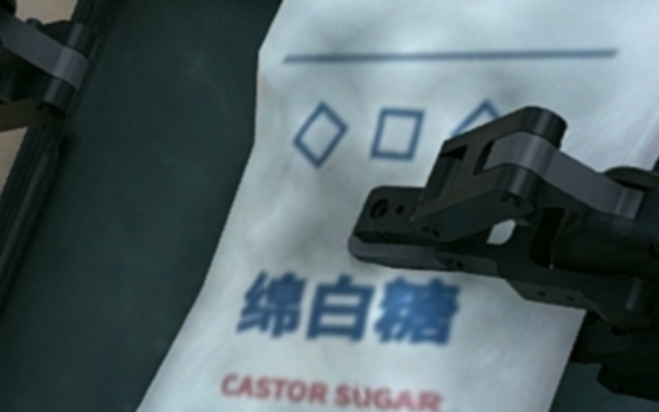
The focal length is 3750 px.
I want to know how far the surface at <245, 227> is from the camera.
Roughly 106.0 cm.
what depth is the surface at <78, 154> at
Roughly 116.1 cm.
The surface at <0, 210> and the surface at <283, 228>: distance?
Roughly 11.4 cm.
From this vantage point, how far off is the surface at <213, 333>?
Roughly 104.6 cm.
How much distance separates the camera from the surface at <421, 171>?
Roughly 103.0 cm.
